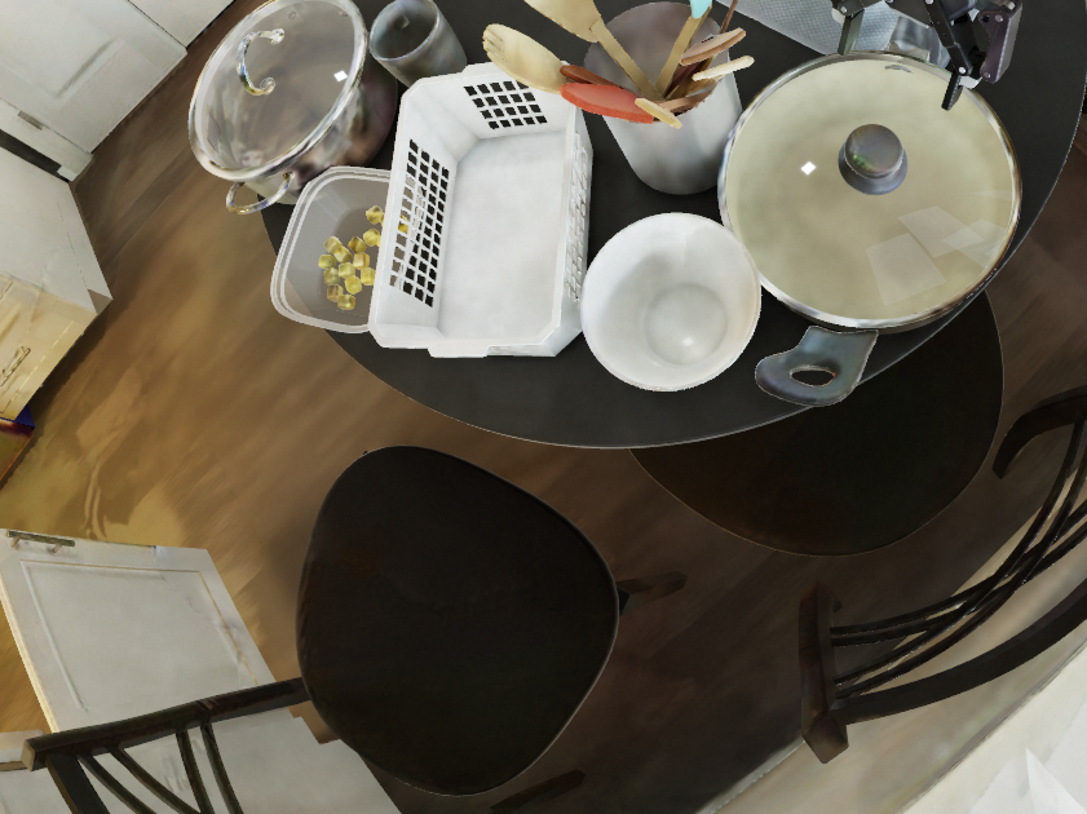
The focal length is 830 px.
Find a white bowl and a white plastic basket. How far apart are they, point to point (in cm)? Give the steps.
White bowl: at (657, 282), depth ≈ 78.4 cm
White plastic basket: at (485, 253), depth ≈ 85.8 cm
Gap in the image plane ≈ 18.2 cm
Depth gap = 85.8 - 78.4 = 7.4 cm
Total distance = sqrt(gap in the image plane^2 + depth gap^2) = sqrt(18.2^2 + 7.4^2) = 19.6 cm
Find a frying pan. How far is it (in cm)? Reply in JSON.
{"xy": [817, 341], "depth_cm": 68.7}
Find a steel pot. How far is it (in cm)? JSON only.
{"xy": [356, 137], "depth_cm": 87.8}
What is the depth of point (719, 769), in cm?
134.5
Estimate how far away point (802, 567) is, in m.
1.421
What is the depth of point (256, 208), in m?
0.836
